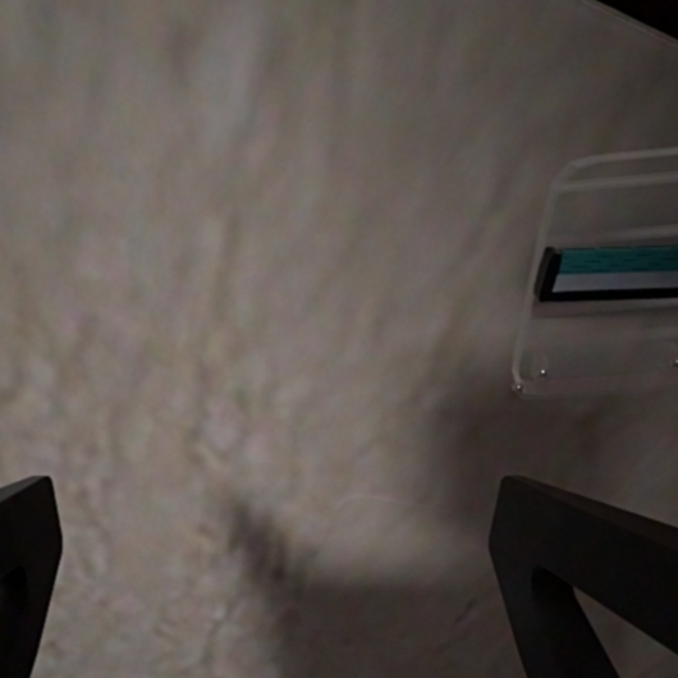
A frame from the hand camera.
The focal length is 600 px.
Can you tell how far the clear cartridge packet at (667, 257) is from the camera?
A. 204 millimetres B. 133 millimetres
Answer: B. 133 millimetres
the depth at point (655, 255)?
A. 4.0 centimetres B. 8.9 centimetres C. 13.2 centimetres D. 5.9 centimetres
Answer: C. 13.2 centimetres
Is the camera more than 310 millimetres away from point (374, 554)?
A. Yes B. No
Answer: B. No
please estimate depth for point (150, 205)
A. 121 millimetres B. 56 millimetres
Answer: A. 121 millimetres
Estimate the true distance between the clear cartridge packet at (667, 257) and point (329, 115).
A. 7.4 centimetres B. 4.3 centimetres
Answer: A. 7.4 centimetres
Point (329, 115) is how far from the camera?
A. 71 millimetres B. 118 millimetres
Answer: B. 118 millimetres
